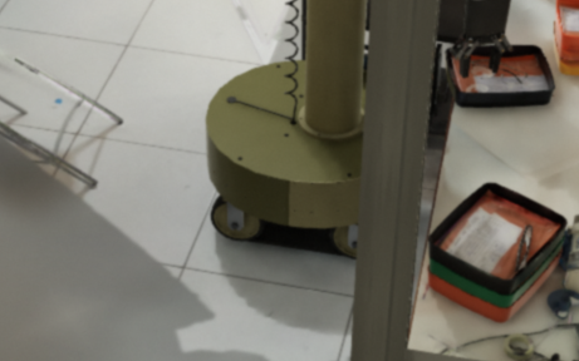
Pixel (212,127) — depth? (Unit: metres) The depth is 3.76 meters.
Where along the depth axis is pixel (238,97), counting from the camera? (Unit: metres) Its depth is about 3.87 meters.
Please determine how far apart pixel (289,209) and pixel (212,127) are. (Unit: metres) Somewhere around 0.33 meters.
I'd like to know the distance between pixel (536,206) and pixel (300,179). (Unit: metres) About 1.14 meters.
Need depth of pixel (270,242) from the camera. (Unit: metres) 3.90 meters.
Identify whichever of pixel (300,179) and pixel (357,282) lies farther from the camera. Pixel (300,179) is deeper.
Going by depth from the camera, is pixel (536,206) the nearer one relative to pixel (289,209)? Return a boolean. true
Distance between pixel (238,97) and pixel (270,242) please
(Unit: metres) Close to 0.43 meters.
